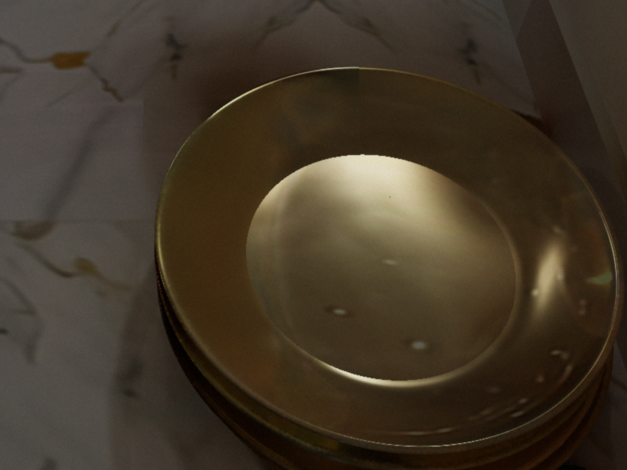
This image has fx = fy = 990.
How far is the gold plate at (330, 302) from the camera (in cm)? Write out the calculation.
Real span ≈ 30.8 cm
Edges: (162, 184), (616, 335)
Span in pixels = √((616 − 162)² + (335 − 184)²) = 478 px
Distance from the camera = focal length × real span / span in pixels = 990 × 30.8 / 478 = 63.8 cm
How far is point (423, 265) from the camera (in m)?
0.680
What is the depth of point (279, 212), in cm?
70.2
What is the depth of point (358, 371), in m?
0.622
